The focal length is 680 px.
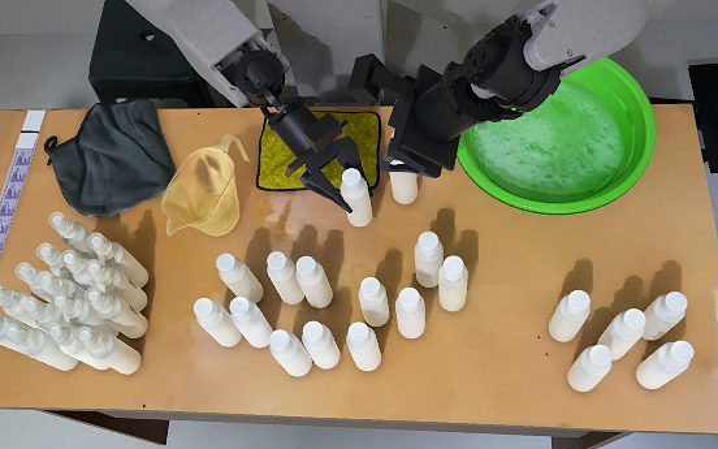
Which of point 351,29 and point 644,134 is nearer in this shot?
point 644,134

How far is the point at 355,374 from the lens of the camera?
3.101 ft

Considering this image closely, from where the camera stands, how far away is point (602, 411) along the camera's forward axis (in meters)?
0.90

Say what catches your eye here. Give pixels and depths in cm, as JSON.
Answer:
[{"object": "white plastic bottle", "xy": [373, 311], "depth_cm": 89.8}, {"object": "yellow plastic measuring jug", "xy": [208, 198], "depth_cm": 107.3}, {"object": "dark grey cloth", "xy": [112, 137], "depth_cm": 112.3}]

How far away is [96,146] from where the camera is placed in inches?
44.14

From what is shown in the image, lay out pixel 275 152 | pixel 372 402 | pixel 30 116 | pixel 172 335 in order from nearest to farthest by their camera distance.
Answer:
pixel 372 402, pixel 172 335, pixel 275 152, pixel 30 116

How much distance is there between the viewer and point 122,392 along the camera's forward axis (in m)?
0.96

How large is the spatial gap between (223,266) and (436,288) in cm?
30.9

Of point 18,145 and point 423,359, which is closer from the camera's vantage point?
point 423,359

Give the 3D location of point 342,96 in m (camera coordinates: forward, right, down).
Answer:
(1.315, -0.032, -0.247)

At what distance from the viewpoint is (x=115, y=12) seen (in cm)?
163.5

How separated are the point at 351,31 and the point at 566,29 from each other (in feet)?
1.94

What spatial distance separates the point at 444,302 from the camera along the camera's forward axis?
37.16 inches

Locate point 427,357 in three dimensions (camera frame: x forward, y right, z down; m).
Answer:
(0.946, 0.095, 0.184)

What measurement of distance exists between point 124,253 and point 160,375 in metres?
0.18

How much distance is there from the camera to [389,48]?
5.081 ft

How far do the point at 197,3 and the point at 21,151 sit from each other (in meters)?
0.44

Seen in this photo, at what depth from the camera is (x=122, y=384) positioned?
96.8 cm
